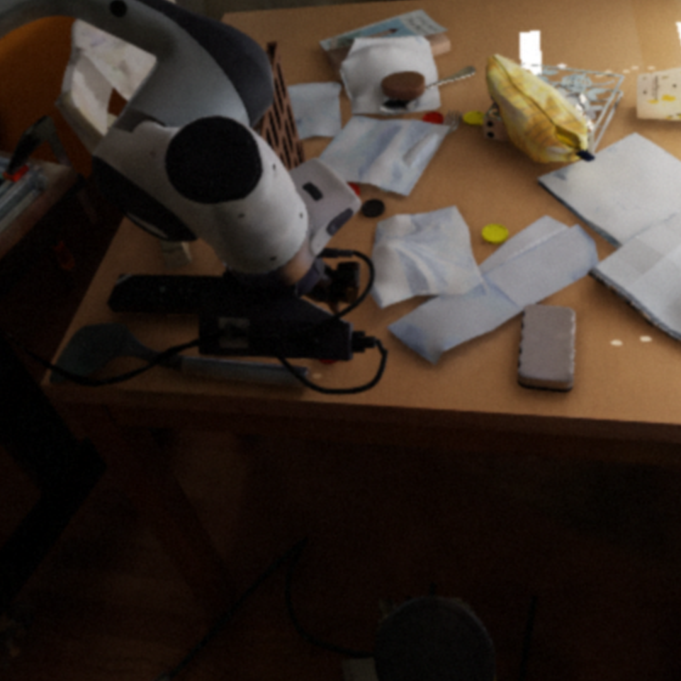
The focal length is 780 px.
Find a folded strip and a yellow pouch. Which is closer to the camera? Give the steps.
Folded strip: pixel (452, 326), depth: about 89.9 cm
Yellow pouch: pixel (535, 111), depth: about 106.2 cm
Depths: 89.9 < 106.2
Closer to the camera: folded strip
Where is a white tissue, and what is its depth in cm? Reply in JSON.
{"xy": [364, 60], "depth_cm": 127.9}
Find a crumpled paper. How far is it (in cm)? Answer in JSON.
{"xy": [442, 236], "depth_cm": 101.7}
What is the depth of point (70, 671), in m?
1.442
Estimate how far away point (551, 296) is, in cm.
92.6
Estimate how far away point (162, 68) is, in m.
0.641
